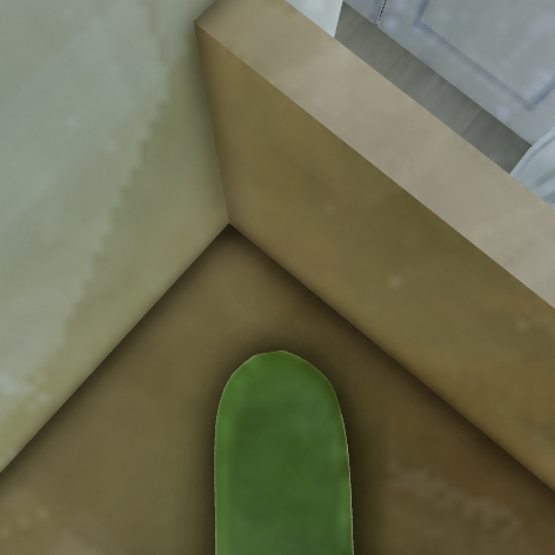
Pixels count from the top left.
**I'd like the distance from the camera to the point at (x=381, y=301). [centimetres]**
About 9.7 centimetres.

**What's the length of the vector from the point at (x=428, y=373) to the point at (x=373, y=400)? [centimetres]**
Around 2.0 centimetres, point to point.

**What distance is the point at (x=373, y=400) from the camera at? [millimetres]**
128 millimetres from the camera.

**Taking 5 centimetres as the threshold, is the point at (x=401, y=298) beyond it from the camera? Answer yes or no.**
Yes

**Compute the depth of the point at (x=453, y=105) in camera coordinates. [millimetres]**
Roughly 1020 millimetres from the viewpoint.

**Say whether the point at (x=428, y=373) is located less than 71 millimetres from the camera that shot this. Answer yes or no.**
No

